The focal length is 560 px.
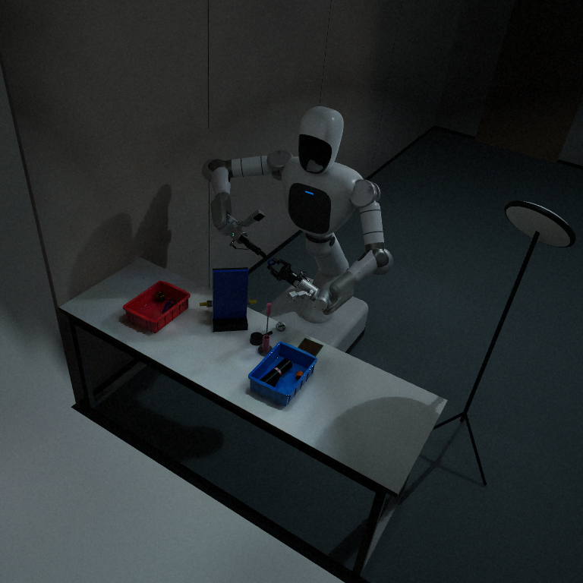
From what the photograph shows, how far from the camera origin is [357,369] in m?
2.272

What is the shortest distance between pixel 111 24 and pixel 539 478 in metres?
2.740

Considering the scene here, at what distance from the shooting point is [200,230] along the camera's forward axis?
3145 mm

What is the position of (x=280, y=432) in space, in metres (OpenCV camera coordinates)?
(-0.039, 0.505, 2.002)

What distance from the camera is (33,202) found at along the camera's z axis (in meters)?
2.110

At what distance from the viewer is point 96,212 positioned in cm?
240.6

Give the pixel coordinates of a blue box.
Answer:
(281,394)

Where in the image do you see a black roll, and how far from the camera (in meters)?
(282, 365), 2.185 meters

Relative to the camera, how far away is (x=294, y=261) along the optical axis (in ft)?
13.169

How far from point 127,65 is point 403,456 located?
6.072 ft

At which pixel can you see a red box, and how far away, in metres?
[146,316], 2.415 metres

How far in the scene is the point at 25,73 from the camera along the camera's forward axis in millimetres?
1891

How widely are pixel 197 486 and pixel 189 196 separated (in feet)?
4.737

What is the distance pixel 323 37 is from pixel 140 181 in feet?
5.599

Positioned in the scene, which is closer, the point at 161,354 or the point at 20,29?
the point at 20,29

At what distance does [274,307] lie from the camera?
3125 mm

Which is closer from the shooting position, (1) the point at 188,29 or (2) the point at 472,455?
(1) the point at 188,29

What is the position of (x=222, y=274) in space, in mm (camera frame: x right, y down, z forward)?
(-281, -69, 2259)

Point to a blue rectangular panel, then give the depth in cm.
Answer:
(225, 303), 235.1 cm

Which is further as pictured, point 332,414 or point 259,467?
point 259,467

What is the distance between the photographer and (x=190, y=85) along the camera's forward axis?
2.627m
